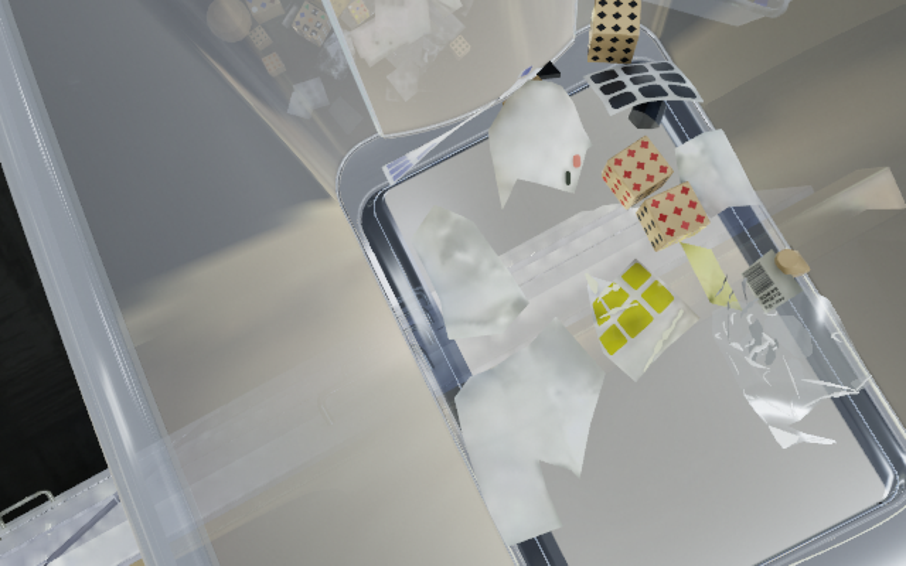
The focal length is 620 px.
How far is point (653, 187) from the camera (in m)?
0.371
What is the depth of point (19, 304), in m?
1.248
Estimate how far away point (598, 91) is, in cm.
39.0
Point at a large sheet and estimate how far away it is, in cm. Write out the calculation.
Position in the image: (549, 423)
Edge pixels: (470, 457), (595, 407)
Size in the image = sqrt((595 - 470)^2 + (457 - 407)^2) = 135 px
True size ≈ 8.2 cm
Depth = focal length * true size / size in the image = 620 * 8.2 / 135 = 37.7 cm
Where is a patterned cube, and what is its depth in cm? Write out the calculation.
Position in the image: (623, 24)
Edge pixels: (589, 29), (639, 32)
Size in the image = sqrt((639 - 589)^2 + (32 - 29)^2) = 50 px
True size ≈ 3.1 cm
Depth = focal length * true size / size in the image = 620 * 3.1 / 50 = 38.4 cm
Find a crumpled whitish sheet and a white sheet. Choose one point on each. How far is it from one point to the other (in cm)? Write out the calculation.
Crumpled whitish sheet: at (479, 273), depth ≈ 39.3 cm
White sheet: at (718, 157), depth ≈ 39.2 cm
Offset in the image plane ≈ 16.9 cm
Depth offset = 39.3 - 39.2 = 0.1 cm
Distance = sqrt(offset in the image plane^2 + depth offset^2) = sqrt(16.9^2 + 0.1^2) = 16.9 cm
